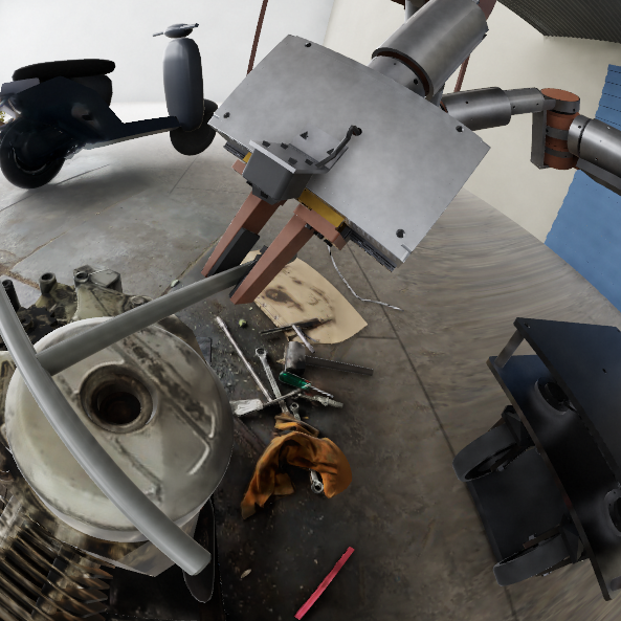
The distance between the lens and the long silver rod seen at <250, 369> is 29.0 inches.
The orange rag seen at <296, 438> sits 23.6 inches from the camera.
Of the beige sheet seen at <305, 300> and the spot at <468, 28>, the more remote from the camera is the beige sheet seen at <305, 300>.
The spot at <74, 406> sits 4.7 inches from the camera.
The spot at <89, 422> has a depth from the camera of 4.6 inches.
